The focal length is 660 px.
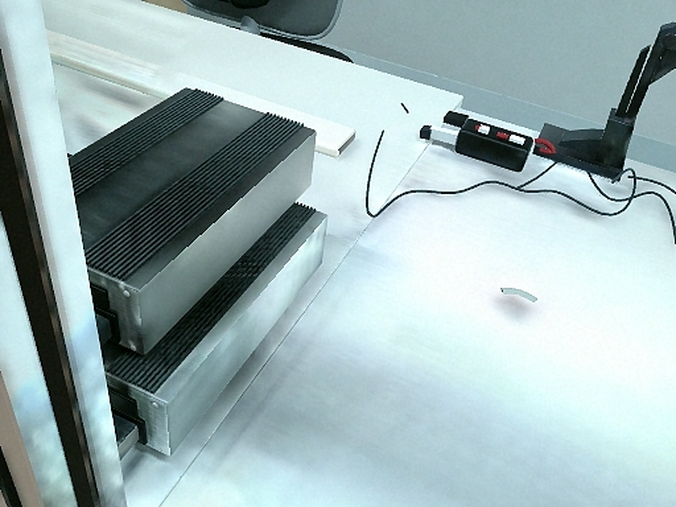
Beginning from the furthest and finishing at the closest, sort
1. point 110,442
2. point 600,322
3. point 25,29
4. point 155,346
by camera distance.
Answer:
1. point 600,322
2. point 155,346
3. point 110,442
4. point 25,29

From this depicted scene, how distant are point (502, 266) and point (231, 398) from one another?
0.963 feet

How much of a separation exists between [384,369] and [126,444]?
0.654 ft

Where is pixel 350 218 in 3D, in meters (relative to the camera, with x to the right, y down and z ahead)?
(0.013, -0.035, 0.656)

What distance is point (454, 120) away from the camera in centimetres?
78.9

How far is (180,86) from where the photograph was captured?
0.799 m

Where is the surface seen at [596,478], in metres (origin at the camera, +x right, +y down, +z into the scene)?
(0.178, 0.155, 0.454)

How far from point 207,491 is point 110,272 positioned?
0.153 meters

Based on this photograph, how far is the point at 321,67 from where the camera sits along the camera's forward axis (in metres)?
0.926

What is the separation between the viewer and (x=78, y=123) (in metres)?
0.737

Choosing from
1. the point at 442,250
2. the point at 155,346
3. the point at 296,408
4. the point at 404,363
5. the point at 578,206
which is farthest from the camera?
the point at 578,206

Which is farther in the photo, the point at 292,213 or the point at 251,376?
the point at 292,213

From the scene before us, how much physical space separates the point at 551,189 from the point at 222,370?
46.1 centimetres

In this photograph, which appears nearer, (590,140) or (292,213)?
(292,213)

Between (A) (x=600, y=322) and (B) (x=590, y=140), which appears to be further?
(B) (x=590, y=140)

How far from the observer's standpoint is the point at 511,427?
480 millimetres

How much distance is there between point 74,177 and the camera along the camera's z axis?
17.32 inches

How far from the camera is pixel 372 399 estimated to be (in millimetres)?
485

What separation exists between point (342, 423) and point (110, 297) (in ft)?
0.608

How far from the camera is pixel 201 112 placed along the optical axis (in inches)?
20.71

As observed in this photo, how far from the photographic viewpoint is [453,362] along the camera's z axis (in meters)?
0.522

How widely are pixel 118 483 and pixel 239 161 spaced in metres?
0.253

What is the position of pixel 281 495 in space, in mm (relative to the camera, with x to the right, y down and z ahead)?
(-36, 154, 417)
